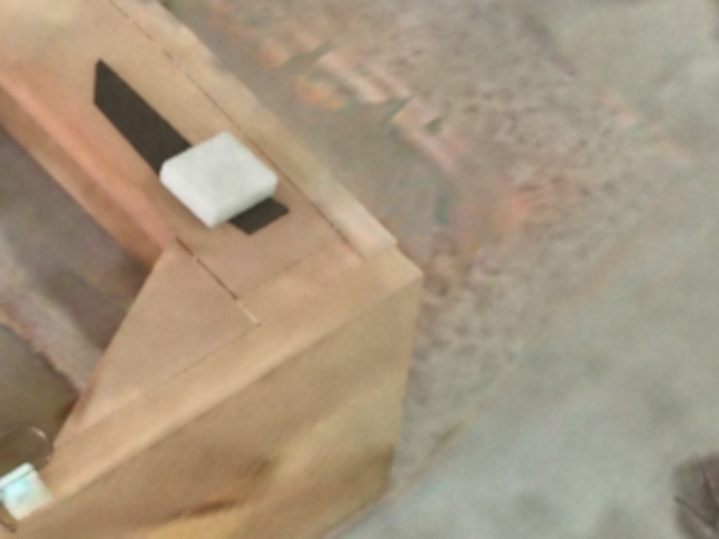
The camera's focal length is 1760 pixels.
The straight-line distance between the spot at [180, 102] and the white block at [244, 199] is 92 millimetres.
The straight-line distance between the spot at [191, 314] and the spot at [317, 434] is 112 millimetres.
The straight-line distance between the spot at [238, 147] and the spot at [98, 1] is 158 millimetres.
